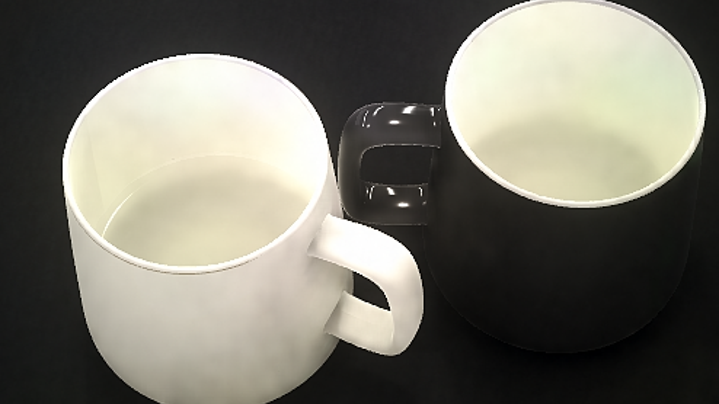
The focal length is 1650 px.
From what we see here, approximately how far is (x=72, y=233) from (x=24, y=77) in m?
0.142

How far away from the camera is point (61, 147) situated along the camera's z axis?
2.040 feet

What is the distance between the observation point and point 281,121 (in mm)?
549

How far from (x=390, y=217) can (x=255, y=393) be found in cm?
7.7

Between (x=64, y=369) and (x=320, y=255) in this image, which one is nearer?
(x=320, y=255)

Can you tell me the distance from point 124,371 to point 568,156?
0.594ft

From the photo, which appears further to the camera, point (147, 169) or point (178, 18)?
point (178, 18)

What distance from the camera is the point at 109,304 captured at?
519 mm

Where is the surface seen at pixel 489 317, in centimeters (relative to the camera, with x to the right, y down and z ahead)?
(4.4, 3.9, 55.8)

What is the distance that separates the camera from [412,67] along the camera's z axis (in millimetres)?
639

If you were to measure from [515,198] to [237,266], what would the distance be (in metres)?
0.087

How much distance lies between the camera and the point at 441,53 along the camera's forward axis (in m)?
0.643

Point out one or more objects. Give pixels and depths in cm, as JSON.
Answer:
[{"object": "white cup", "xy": [168, 215], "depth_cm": 56.8}]

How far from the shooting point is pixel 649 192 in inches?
19.66

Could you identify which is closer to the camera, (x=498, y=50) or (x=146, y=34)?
(x=498, y=50)

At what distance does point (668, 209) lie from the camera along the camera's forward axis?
0.515m

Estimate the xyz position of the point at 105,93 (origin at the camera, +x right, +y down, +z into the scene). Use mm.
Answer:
(-81, -34, 524)

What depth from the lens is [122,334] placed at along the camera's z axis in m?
0.529
